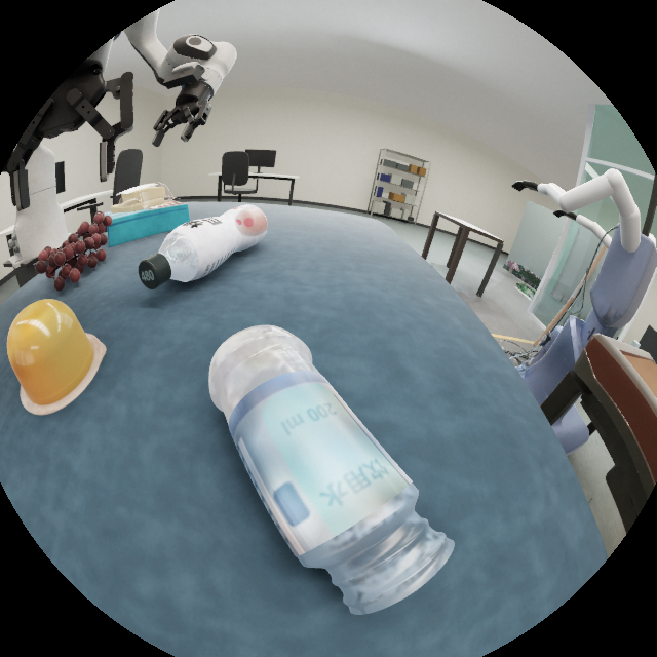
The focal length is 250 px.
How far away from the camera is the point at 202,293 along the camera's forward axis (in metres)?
0.229

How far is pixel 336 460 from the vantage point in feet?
0.224

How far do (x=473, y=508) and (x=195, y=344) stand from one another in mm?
215

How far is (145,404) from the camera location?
11.9 cm

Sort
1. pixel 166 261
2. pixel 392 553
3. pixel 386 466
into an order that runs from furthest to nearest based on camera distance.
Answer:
pixel 166 261 → pixel 386 466 → pixel 392 553

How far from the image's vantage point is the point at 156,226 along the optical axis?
0.363 metres

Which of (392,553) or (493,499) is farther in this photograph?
(493,499)

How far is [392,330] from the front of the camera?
0.230m

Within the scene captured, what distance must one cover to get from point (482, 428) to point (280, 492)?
0.151m

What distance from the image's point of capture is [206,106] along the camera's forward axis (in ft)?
1.088

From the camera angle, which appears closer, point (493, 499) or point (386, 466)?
point (386, 466)

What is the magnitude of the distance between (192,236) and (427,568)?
0.277 m

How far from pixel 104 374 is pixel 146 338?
0.156 ft

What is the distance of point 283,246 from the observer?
14.74 inches

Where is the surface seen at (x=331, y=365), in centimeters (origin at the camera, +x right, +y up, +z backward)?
(0.2, -2.7, -17.8)

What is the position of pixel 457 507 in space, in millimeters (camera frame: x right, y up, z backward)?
(70, -97, -98)

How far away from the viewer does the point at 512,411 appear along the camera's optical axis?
0.161 metres
